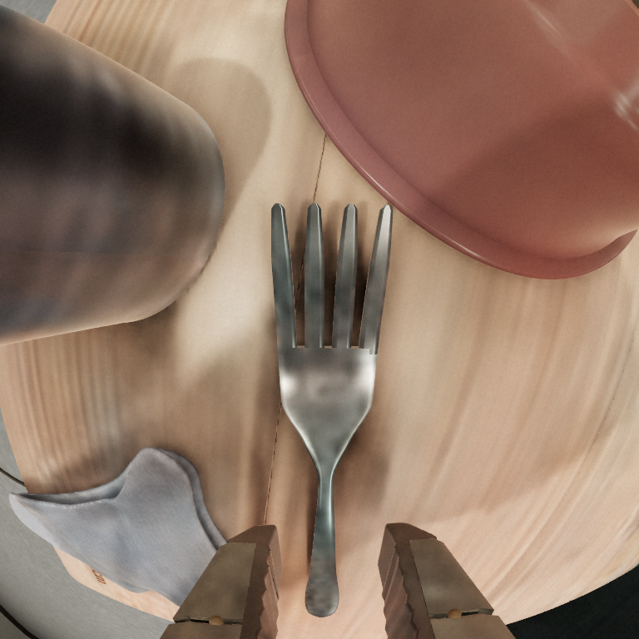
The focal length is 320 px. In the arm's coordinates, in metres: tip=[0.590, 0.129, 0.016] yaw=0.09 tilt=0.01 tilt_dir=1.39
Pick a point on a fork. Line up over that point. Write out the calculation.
Fork: pixel (325, 392)
Spot straight below the gripper: (330, 525)
Offset right in the picture ≈ -0.001 m
Offset up in the picture ≈ 0.050 m
Picture right, in the arm's axes = (cos(yaw), sin(yaw)) = (cos(0.09), sin(0.09)) = (0.996, 0.090)
Picture up, in the arm's axes = (-sin(yaw), cos(yaw)) = (-0.090, 0.996)
Move = offset right × picture right + offset up × picture up = -0.001 × (0.996, 0.090) + 0.050 × (-0.090, 0.996) = (-0.005, 0.050) m
New position = tip + move = (0.590, 0.129) + (-0.005, 0.050) = (0.585, 0.179) m
Distance to move = √((-0.005)² + 0.050²) = 0.050 m
Lined up already (within 0.02 m)? 0.050 ≥ 0.02, so no
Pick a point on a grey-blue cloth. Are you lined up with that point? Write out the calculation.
Grey-blue cloth: pixel (111, 527)
Spot straight below the gripper: (330, 525)
Offset right in the picture ≈ -0.102 m
Offset up in the picture ≈ -0.029 m
Picture right, in the arm's axes = (cos(yaw), sin(yaw)) = (cos(0.09), sin(0.09)) = (0.996, 0.090)
Picture up, in the arm's axes = (-sin(yaw), cos(yaw)) = (-0.090, 0.996)
Move = offset right × picture right + offset up × picture up = -0.102 × (0.996, 0.090) + (-0.029) × (-0.090, 0.996) = (-0.099, -0.038) m
New position = tip + move = (0.590, 0.129) + (-0.099, -0.038) = (0.491, 0.091) m
Distance to move = √((-0.099)² + (-0.038)²) = 0.106 m
Lined up (within 0.02 m)? 0.106 ≥ 0.02, so no
